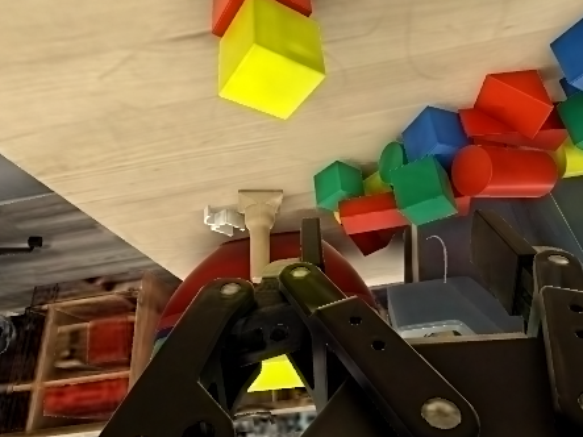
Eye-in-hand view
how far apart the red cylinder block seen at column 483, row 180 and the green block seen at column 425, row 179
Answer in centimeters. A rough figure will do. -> My estimate is 3 cm.
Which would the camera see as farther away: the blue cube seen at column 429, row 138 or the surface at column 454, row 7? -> The blue cube seen at column 429, row 138 lies farther out.
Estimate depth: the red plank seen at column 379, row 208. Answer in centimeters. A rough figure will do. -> 30 cm from the camera.
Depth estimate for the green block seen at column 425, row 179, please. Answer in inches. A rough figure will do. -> Roughly 10 in.
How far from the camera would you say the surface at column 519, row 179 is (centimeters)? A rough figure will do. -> About 25 cm.
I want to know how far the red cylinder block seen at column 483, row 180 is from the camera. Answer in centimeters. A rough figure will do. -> Estimated at 24 cm.
